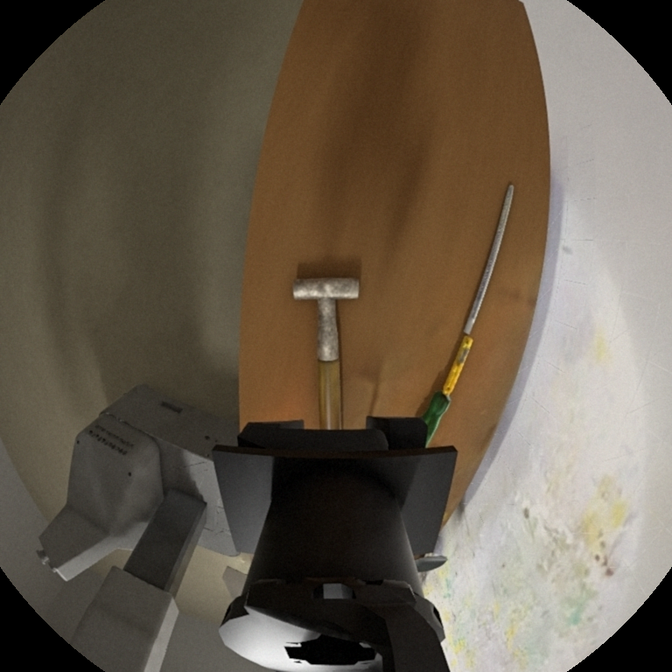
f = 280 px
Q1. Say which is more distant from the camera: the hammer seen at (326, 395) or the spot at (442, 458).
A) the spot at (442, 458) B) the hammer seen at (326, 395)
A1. B

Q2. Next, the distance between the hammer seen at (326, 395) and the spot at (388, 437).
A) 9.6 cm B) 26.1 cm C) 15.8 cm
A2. C

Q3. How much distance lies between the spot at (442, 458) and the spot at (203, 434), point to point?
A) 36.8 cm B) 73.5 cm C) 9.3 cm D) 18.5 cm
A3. B

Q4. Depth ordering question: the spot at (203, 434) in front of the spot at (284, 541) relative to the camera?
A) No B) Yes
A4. A

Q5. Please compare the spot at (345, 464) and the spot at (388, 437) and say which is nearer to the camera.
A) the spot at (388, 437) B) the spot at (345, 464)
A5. B

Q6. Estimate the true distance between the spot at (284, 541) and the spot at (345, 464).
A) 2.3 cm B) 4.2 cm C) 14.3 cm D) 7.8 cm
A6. B

